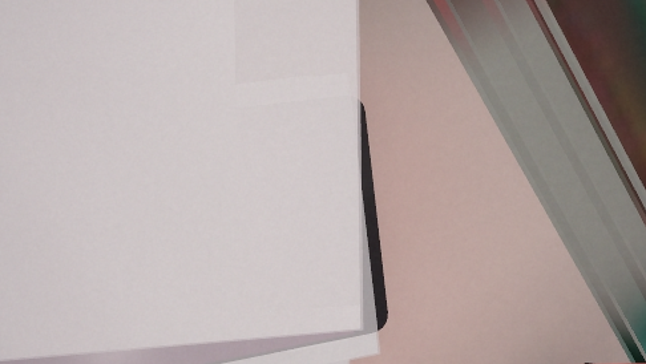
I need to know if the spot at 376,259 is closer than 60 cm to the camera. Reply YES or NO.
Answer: YES
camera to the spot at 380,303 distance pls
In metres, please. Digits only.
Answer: 0.280
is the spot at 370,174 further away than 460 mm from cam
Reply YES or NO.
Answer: NO
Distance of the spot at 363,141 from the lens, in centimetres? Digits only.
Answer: 27.7
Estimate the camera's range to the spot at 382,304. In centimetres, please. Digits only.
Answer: 28.0
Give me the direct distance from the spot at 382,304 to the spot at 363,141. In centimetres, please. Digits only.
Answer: 5.2
